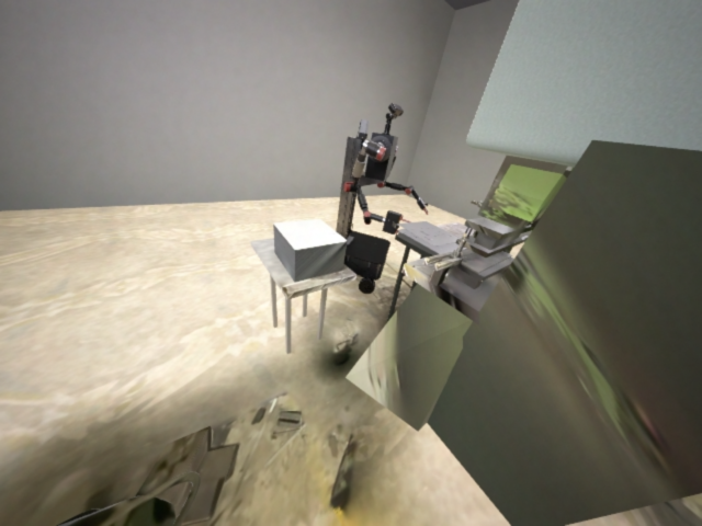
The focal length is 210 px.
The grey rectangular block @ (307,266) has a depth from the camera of 0.96 m.
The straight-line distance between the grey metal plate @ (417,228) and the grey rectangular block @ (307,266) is 0.68 m.
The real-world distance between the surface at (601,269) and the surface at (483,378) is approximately 0.53 m.
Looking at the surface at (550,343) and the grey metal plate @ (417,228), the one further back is the grey metal plate @ (417,228).
